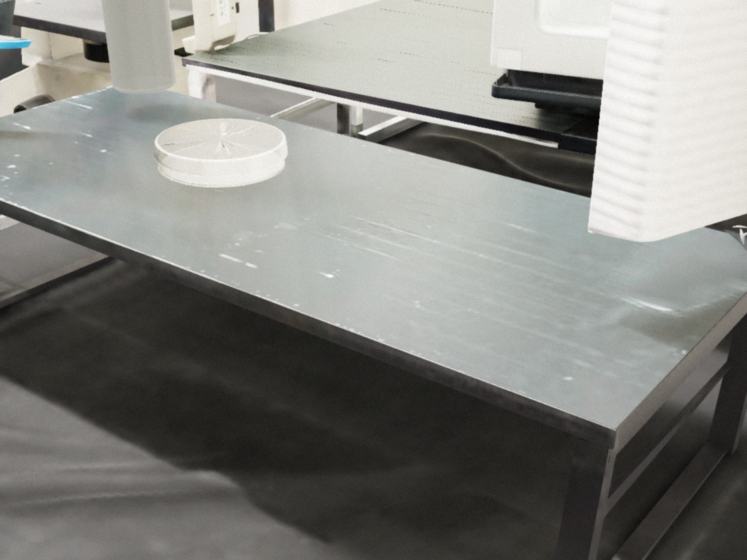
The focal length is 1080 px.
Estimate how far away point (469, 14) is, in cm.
121.5
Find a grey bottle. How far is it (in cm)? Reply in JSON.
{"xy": [149, 61], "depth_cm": 84.7}
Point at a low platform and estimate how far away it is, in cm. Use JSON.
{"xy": [584, 354], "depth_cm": 54.3}
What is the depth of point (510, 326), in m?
0.568
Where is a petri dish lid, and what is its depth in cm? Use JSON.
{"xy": [247, 149], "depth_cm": 75.1}
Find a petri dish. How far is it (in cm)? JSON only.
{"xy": [244, 181], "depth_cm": 74.4}
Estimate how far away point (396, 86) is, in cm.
95.5
